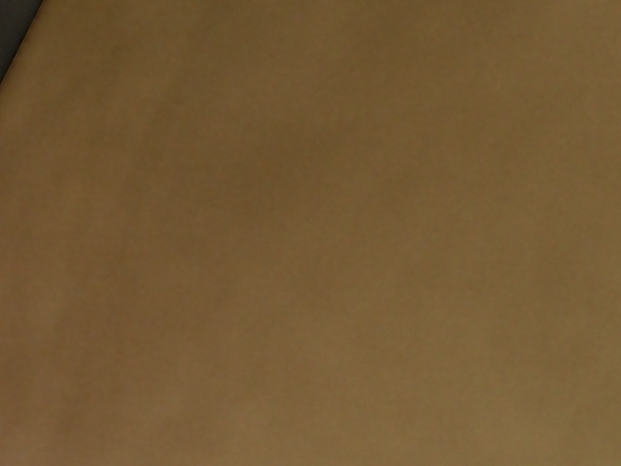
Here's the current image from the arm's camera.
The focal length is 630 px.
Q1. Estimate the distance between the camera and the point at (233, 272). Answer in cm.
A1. 11.3

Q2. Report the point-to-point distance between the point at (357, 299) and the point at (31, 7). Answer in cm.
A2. 8.2

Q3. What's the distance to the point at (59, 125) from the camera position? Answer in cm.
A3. 11.8

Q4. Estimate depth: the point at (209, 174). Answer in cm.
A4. 11.6

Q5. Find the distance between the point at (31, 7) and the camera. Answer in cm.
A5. 12.0

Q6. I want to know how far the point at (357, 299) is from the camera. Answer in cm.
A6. 11.1

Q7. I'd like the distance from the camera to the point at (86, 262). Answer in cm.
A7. 11.3

